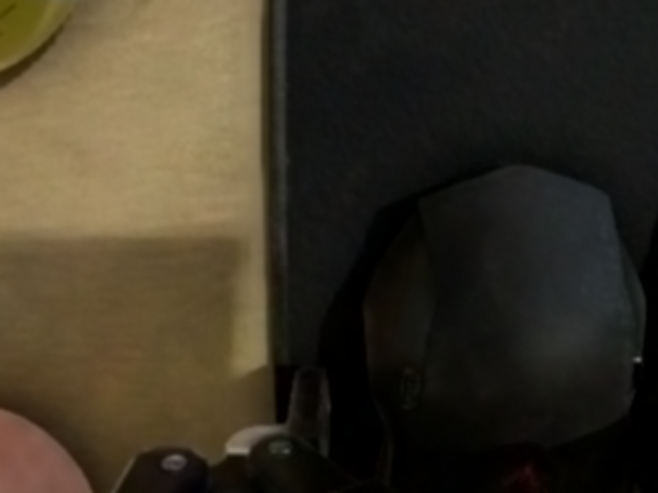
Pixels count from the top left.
Depth reading at point (x=373, y=290)? Measure in centimetres. Round it. Digits only. -> 15
Guess how far point (x=418, y=300) is from the lens. Measure in centimetres. Round it. Digits only. -> 13
For the log: distance between point (x=86, y=43) and point (x=579, y=200)? Measure in centimetres. Round it. Digits only. -> 12
Tell me the distance from the viewpoint to point (x=86, y=43). Measure in centimetres. Round it. Digits only. -> 15
Range to point (x=455, y=131)? Measure in centimetres. Round it. Digits only. -> 15
I want to know how far point (x=618, y=176) is from the camera. Measure in centimetres. Round it. Digits only. -> 15
Range to point (x=579, y=200)? Measure in centimetres. Round it. Digits only. -> 14
Depth estimate for point (x=88, y=229), please. Measure in centimetres. Round it. Digits only. -> 16
